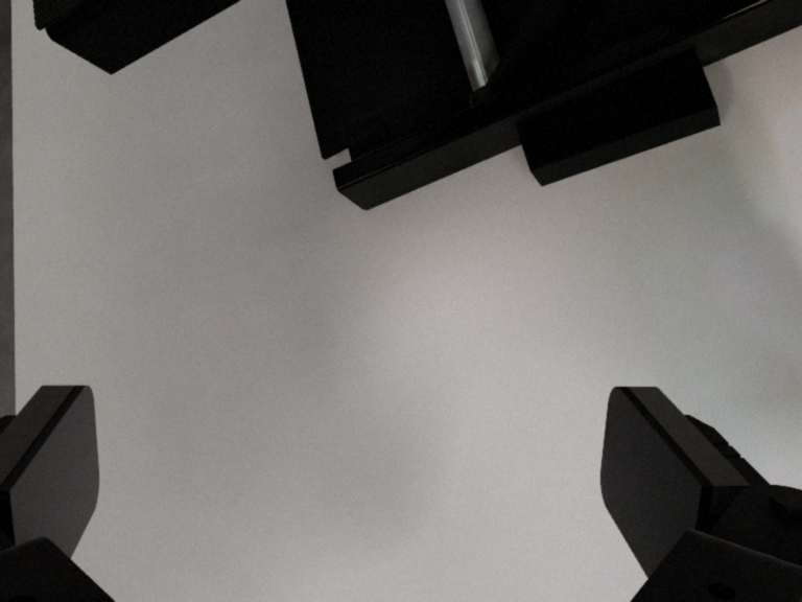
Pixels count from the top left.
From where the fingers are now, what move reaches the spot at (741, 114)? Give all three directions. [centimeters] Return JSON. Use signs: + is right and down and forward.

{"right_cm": 24.4, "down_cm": -2.3, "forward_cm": 37.6}

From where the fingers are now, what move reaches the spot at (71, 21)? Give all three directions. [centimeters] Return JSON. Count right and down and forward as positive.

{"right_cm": -11.8, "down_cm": -7.3, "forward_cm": 27.6}

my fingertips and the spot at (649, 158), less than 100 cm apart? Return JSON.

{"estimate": true}

